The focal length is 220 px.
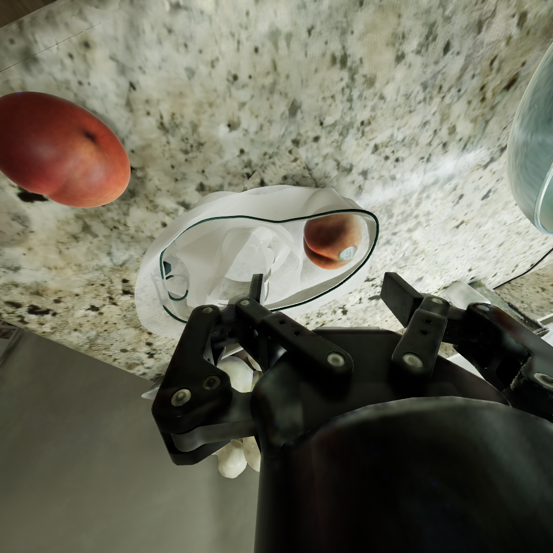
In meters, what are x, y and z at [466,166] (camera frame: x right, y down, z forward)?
(0.239, -0.139, 0.272)

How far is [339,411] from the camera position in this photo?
0.208 feet

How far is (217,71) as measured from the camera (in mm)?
154

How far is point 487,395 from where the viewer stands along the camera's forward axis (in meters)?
0.07

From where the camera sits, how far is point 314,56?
0.16 meters

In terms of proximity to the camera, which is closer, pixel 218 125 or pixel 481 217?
pixel 218 125

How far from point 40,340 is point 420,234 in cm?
162.4

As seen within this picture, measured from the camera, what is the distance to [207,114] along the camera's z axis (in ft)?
0.55

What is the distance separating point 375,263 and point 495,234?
0.820 feet

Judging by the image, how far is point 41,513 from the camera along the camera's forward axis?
566mm

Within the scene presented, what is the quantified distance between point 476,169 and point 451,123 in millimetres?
92

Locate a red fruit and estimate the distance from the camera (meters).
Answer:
[55, 127], 0.113 meters

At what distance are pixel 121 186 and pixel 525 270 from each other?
827mm

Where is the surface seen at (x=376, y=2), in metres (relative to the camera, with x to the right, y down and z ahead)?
(0.071, -0.195, 0.153)

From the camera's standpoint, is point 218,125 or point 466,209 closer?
point 218,125

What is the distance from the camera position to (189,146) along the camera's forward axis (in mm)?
178

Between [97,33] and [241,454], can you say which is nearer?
[97,33]

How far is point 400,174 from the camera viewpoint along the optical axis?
0.25 m
